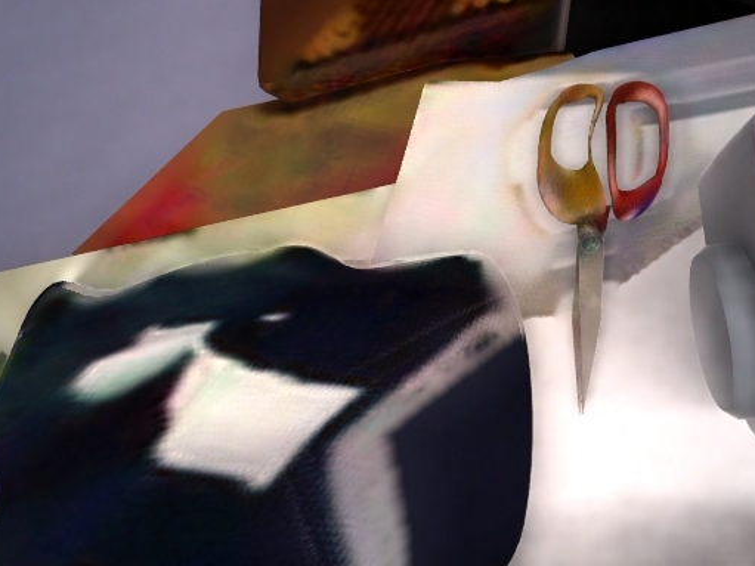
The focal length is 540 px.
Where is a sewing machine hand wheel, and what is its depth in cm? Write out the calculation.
Location: (738, 303)
Edge pixels: (717, 244), (746, 419)
Size in pixels = √((746 − 717)² + (419 − 244)²) = 177 px
Actual size ≈ 7.7 cm
Depth = focal length × actual size / size in pixels = 540 × 7.7 / 177 = 23.5 cm
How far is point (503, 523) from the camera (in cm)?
39.6
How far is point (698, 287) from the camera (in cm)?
26.3
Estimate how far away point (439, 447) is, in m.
0.389
